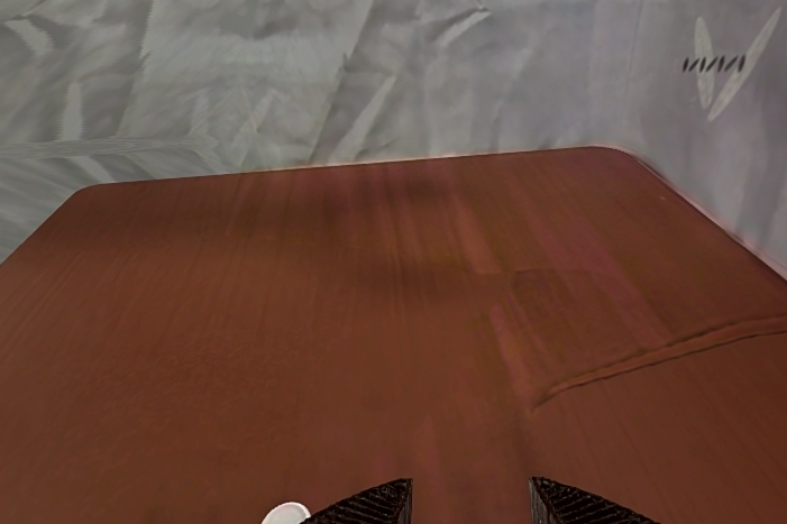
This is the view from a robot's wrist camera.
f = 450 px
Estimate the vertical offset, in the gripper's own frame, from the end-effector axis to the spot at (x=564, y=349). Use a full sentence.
The gripper-frame vertical offset from the gripper line to the spot at (x=564, y=349) comes out to 4.5 cm up.

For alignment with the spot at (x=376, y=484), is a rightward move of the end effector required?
no

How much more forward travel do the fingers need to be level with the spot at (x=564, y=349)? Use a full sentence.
Measured along the approach axis, the fingertips are short of the spot at (x=564, y=349) by 14.0 cm.

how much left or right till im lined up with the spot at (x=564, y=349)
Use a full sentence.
Centering the tool tip on the spot at (x=564, y=349) calls for a sideways translation of 6.7 cm right.

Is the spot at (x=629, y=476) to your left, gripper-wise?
no

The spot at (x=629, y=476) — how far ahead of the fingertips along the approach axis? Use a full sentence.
In the gripper's forward direction, the gap from the tips to the spot at (x=629, y=476) measures 8.2 cm.

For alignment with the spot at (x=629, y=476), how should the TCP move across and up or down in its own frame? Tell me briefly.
The gripper should go 8.1 cm right and 1.3 cm down.

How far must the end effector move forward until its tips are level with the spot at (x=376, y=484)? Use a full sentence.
To be level with the spot at (x=376, y=484), the gripper must still advance 7.8 cm.

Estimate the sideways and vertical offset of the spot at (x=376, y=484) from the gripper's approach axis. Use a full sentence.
It's 4.1 cm left and 1.5 cm down in the gripper's frame.

